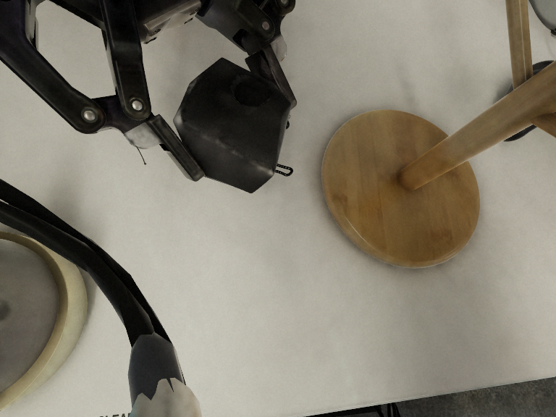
- How far into the scene is the small black box at <243, 115>, counting from the camera?
A: 0.14 m
B: 0.24 m
- A: 0.14 m
- Depth-wise, the point at <442, 330> or the beige masking tape at <61, 272>: which comes first?
A: the point at <442, 330>
B: the beige masking tape at <61, 272>
- B: the beige masking tape at <61, 272>
- From the camera's point of view, is the wooden holder at <389, 208> more than 0.2 m away?
A: Yes
B: No
- A: Yes
- How far from the small black box at <243, 115> is the wooden holder at <389, 208>?
A: 0.17 m
B: 0.98 m
C: 0.55 m
D: 0.30 m
- A: 0.17 m
- depth of the point at <221, 309>
A: 0.22 m
B: 0.45 m
C: 0.92 m
- A: 0.22 m
